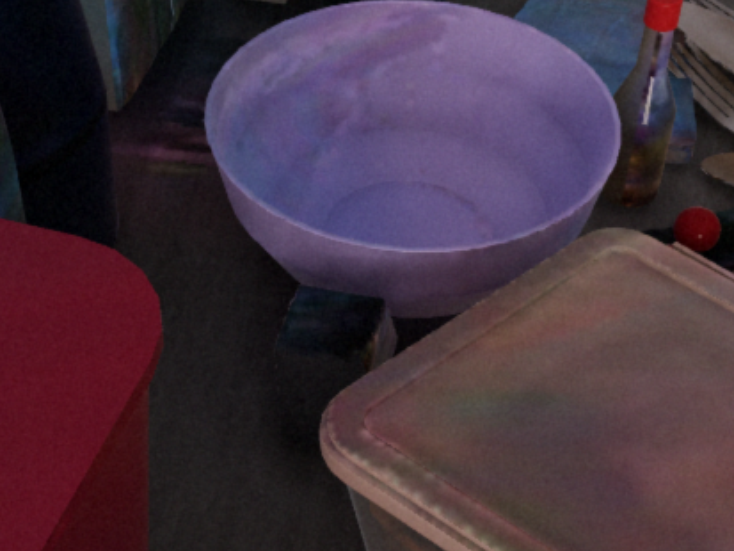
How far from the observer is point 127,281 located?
293 millimetres

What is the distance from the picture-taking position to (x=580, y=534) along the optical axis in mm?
343

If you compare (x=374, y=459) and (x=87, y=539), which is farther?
(x=374, y=459)

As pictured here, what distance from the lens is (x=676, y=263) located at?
0.414 meters

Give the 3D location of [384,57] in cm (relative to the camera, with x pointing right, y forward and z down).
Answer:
(0.7, 54.5, -8.7)

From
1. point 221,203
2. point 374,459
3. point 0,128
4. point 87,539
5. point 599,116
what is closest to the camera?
point 87,539

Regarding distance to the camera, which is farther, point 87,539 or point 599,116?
point 599,116

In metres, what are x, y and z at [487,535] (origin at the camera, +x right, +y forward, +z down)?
(0.030, 0.339, 0.066)

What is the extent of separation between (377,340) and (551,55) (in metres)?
0.151

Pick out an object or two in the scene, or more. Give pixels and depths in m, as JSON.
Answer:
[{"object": "bowl", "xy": [512, 123], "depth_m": 0.538}, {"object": "food box lid", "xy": [654, 493], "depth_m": 0.353}]

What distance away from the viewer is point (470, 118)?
54.7 cm

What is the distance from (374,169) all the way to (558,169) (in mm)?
76

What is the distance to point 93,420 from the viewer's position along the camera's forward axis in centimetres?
26.5

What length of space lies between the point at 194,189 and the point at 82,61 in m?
0.098

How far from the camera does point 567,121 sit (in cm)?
51.8

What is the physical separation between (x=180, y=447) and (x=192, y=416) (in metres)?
0.014

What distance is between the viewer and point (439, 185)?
1.785 feet

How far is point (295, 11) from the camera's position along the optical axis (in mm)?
649
